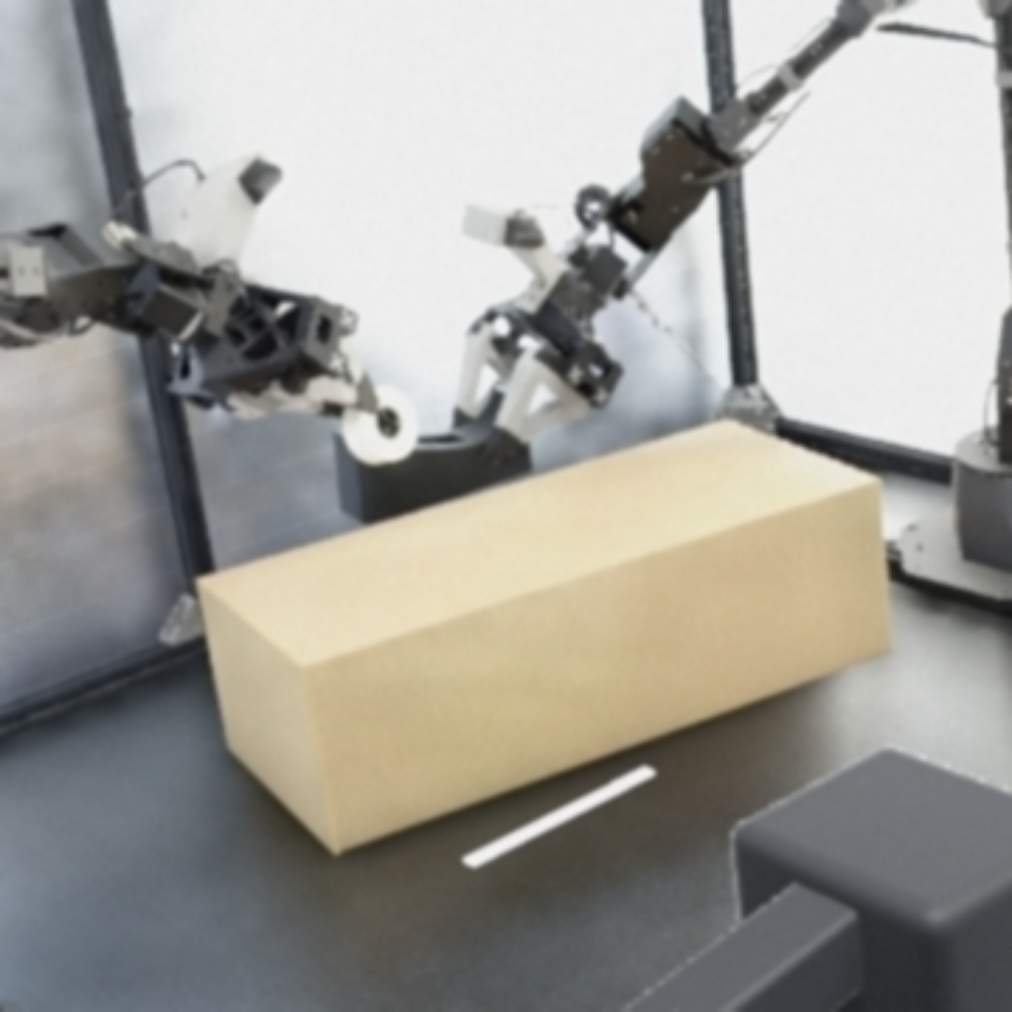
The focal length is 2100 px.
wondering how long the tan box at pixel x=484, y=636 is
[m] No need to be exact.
0.5 m.
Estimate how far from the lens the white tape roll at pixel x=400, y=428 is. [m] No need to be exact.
1.4 m.
